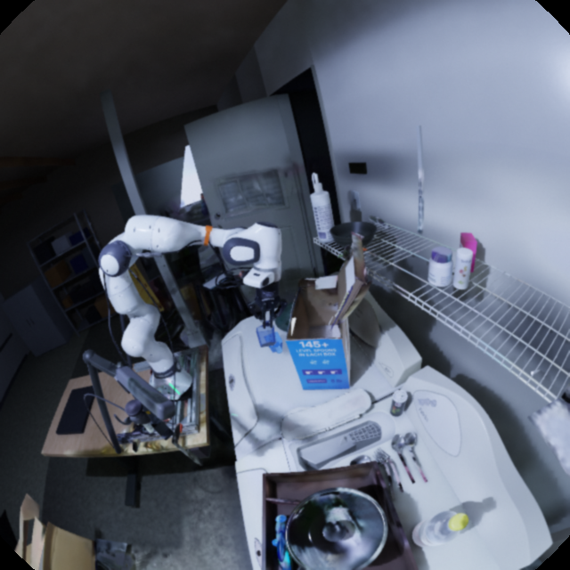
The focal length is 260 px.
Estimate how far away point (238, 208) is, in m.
2.333
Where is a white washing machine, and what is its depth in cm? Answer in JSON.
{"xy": [234, 381], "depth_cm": 100.3}
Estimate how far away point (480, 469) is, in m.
0.374
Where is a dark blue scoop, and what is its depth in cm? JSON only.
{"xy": [269, 337], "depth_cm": 91.0}
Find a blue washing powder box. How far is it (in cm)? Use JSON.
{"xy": [320, 358], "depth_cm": 74.3}
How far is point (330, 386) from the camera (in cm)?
81.1
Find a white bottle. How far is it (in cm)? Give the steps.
Position in the image: (321, 202)
Opposite edges: (315, 173), (328, 242)
Apparent size = √((328 − 315)² + (242 − 173)²) = 70 px
Physical size ≈ 29.4 cm
Distance = focal length × physical size / apparent size = 260 × 29.4 / 70 = 109.2 cm
